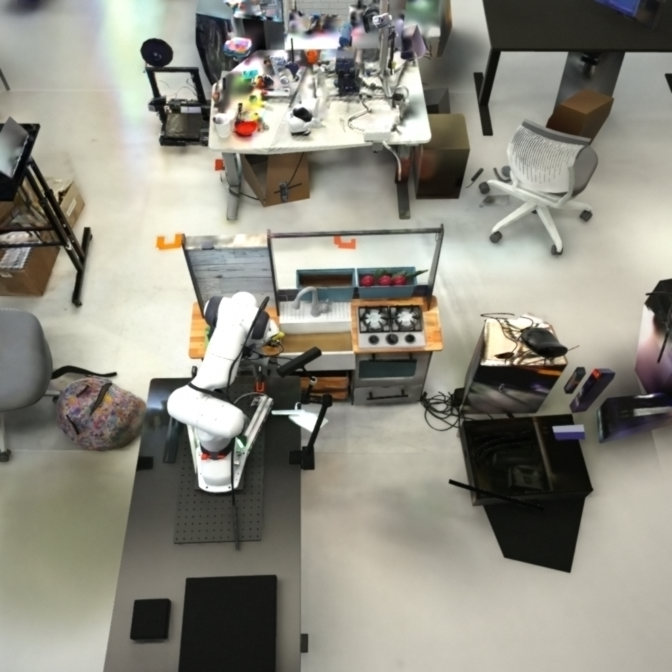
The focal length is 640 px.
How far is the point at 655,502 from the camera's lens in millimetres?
3028

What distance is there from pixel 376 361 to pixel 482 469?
79.9 centimetres

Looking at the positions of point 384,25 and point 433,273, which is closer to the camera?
point 433,273

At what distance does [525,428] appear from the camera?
317.5 centimetres

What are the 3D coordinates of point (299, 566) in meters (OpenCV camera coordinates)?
(-0.124, 0.784, 2.189)

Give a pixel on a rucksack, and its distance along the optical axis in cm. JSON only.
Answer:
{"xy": [90, 424], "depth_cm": 303.4}

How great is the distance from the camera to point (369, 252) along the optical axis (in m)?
3.808

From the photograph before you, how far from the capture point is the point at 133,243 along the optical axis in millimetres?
3852

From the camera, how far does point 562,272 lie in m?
3.729

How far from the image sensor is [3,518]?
9.836 ft

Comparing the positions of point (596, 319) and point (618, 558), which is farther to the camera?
point (596, 319)

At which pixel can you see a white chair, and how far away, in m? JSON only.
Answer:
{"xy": [541, 170], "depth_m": 3.353}

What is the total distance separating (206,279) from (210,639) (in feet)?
4.592

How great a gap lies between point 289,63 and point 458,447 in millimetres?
2295

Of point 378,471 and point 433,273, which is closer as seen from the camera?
point 433,273

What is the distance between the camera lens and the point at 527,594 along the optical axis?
9.247ft

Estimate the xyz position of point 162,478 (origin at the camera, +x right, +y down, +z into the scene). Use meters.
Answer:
(-0.635, 0.520, 2.349)

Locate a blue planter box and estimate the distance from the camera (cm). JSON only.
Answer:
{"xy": [342, 281], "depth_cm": 287.0}

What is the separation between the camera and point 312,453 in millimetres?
2350

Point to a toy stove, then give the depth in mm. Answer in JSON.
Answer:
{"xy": [369, 327], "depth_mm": 2849}

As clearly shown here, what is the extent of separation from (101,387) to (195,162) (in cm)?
176.1

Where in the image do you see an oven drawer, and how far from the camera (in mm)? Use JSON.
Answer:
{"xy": [386, 395], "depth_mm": 3190}
